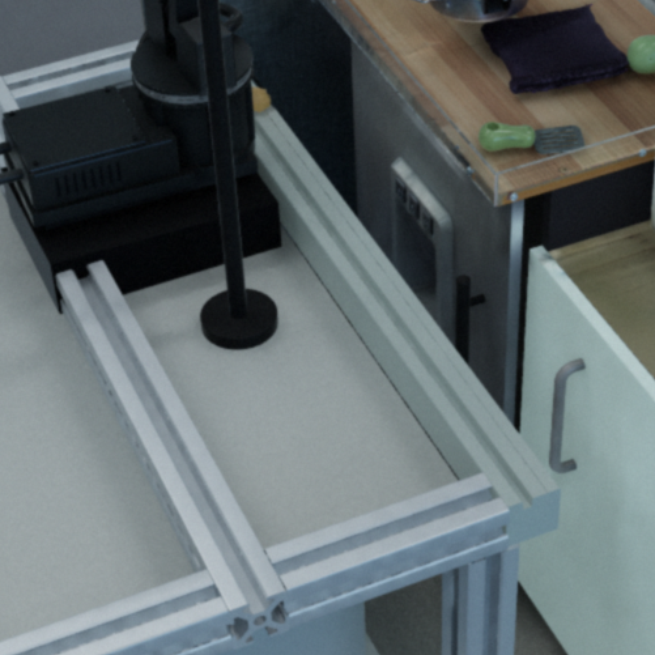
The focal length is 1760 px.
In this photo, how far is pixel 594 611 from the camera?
156.2cm

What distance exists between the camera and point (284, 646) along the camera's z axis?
136.4 centimetres

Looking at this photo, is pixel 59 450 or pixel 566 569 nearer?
pixel 59 450

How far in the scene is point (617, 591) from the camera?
1498 millimetres

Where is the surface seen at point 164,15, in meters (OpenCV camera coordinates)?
(-0.127, -0.243, 1.378)

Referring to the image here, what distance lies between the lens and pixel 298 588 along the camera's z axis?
3.665ft

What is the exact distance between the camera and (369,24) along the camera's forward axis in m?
1.592

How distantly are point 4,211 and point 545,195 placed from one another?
0.453 metres

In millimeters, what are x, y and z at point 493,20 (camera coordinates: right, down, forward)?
(141, -261, 1513)

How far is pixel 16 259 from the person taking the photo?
56.72 inches

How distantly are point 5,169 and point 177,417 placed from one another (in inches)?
12.98

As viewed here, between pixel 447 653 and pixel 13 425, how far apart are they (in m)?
0.360

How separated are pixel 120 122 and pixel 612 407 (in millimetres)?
448

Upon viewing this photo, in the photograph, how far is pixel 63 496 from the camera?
1.238 meters

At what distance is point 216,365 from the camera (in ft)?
4.378

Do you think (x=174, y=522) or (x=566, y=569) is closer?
(x=174, y=522)

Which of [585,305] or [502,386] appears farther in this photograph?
[502,386]
